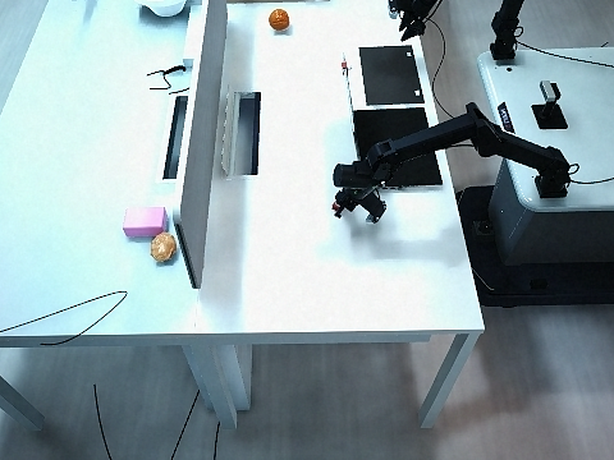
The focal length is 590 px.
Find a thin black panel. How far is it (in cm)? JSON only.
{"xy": [395, 78], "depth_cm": 195.9}
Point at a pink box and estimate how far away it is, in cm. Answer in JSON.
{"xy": [147, 224], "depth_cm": 159.4}
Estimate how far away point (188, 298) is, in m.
1.500
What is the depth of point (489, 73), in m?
1.956
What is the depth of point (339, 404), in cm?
207.4
